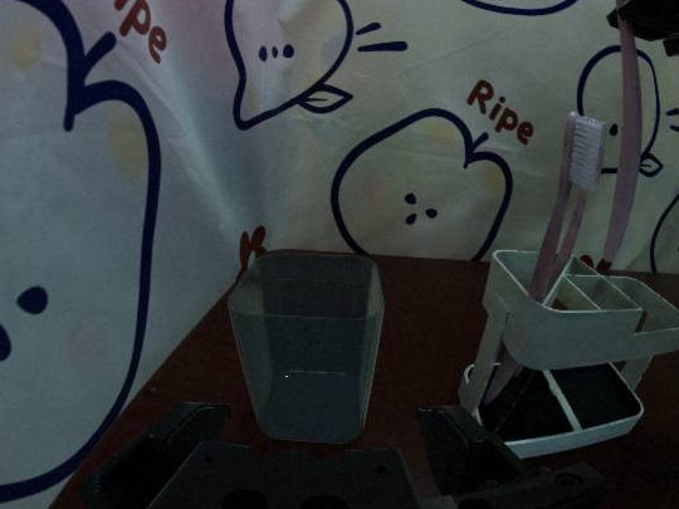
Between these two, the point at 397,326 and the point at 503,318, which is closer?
the point at 503,318

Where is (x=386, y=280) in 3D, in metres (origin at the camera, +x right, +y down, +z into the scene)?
(0.060, 0.033, 0.396)

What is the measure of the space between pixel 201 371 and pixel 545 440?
0.254 m

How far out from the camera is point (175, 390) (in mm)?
204

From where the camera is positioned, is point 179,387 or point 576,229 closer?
point 576,229

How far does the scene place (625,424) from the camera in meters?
0.136

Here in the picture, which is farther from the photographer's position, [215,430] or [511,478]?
[215,430]

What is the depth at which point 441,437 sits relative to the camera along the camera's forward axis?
8.7 centimetres

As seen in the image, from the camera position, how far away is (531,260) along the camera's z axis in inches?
7.26

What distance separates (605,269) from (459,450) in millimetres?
578

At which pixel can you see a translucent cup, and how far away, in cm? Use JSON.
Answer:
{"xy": [328, 319], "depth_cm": 13.2}

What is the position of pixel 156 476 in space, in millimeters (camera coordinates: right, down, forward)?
(-53, 65, 65)

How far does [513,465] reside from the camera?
0.053 m

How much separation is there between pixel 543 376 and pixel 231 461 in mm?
242

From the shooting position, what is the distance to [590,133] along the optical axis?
0.257 ft

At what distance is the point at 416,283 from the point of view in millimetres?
390

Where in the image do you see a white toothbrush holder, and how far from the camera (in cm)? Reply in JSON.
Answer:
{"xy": [585, 386], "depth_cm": 18.5}

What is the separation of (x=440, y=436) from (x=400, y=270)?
0.343m

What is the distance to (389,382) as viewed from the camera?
0.228 metres
